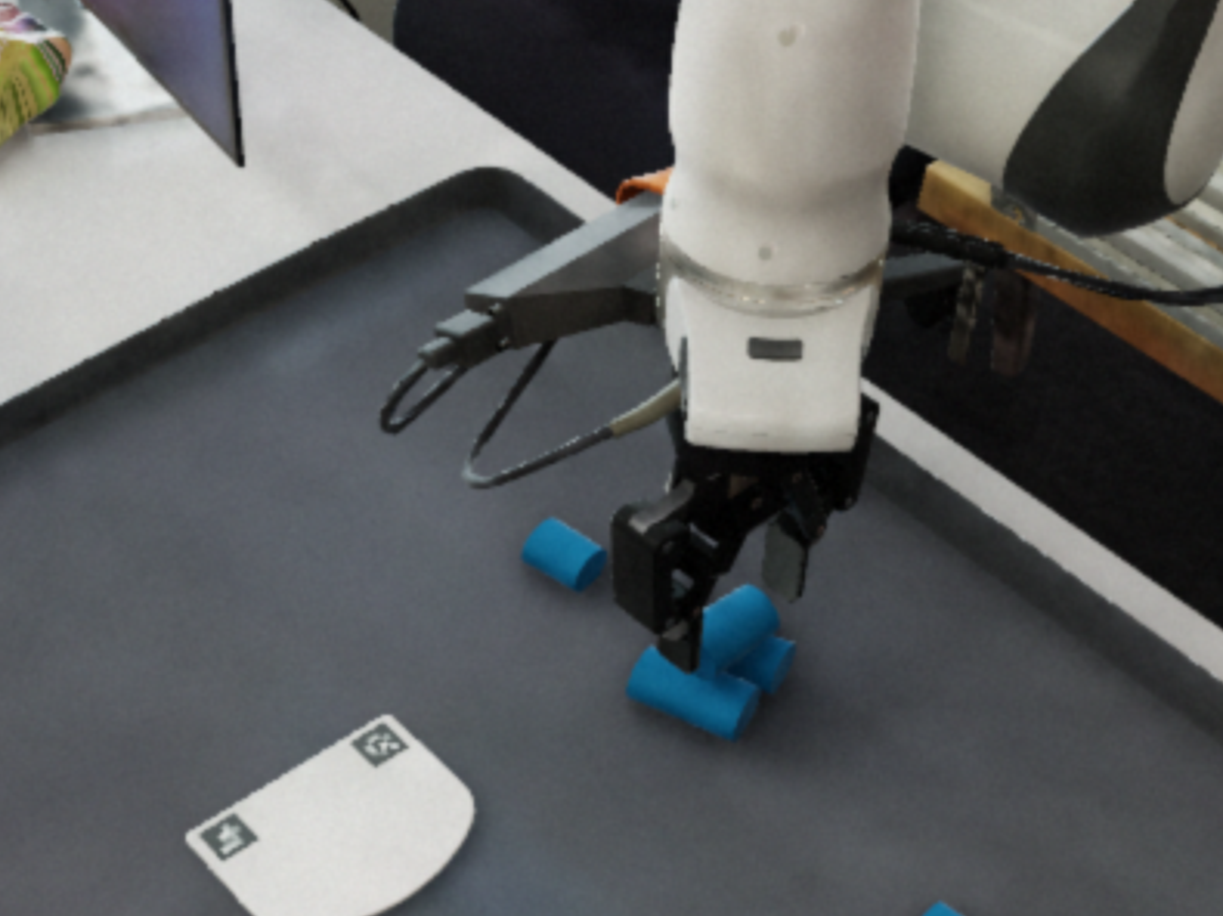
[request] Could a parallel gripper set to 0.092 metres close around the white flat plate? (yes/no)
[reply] no
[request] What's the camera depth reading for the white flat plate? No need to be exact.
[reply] 1.01 metres
